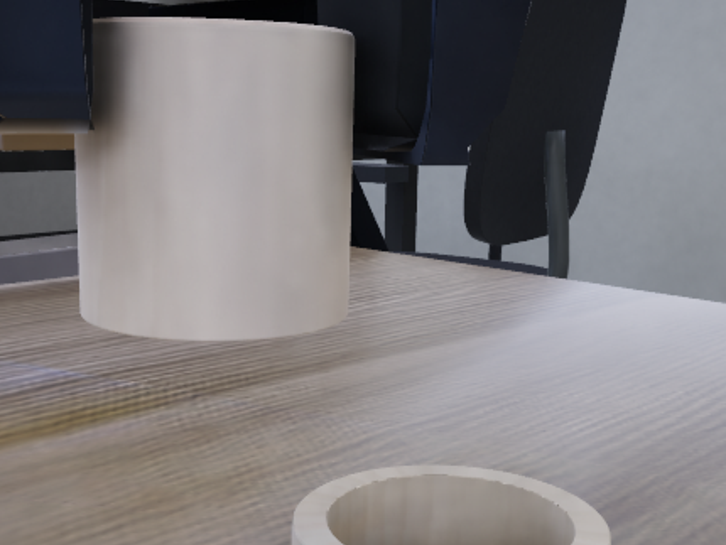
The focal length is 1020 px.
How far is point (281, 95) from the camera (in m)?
0.095
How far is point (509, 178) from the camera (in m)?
1.651
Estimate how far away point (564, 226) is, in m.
1.740
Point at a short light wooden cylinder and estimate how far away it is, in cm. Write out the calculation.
Pixel: (178, 184)
Opposite edges: (208, 342), (216, 18)
Size in the image = sqrt((216 - 208)^2 + (342 - 18)^2) = 324 px
True size ≈ 3.0 cm
Depth = focal length * true size / size in the image = 1020 * 3.0 / 324 = 9.4 cm
